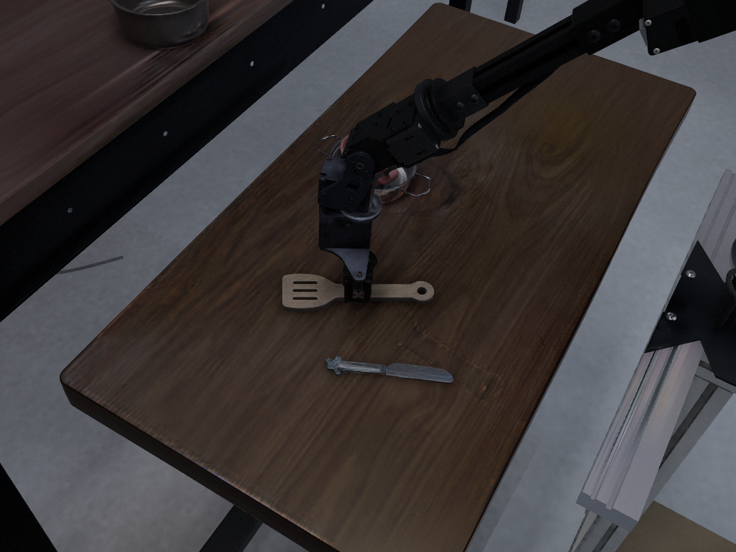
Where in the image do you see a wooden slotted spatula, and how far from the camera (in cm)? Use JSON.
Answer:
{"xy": [310, 295], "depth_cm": 77.7}

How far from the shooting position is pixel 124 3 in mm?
1006

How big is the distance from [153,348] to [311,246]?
0.198 m

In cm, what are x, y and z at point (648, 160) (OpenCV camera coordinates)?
(34.3, -14.1, 95.4)

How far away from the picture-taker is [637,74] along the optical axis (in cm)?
107.4

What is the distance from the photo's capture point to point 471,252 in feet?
2.750

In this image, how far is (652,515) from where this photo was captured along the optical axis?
126.9cm

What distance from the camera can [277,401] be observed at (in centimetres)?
70.5

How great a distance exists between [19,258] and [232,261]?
0.833ft

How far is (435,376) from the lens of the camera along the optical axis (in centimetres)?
72.7

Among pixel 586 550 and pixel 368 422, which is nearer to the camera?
pixel 368 422

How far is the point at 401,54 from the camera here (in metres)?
1.077

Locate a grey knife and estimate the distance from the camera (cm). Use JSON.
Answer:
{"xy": [414, 374], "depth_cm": 72.8}

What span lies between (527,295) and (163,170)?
1.714ft

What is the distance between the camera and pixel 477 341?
761 mm

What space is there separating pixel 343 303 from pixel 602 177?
36.7 centimetres

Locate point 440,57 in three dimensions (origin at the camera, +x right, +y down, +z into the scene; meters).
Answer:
(0.100, -0.302, 1.077)

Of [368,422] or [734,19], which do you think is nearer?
[734,19]

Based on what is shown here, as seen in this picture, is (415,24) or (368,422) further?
(415,24)
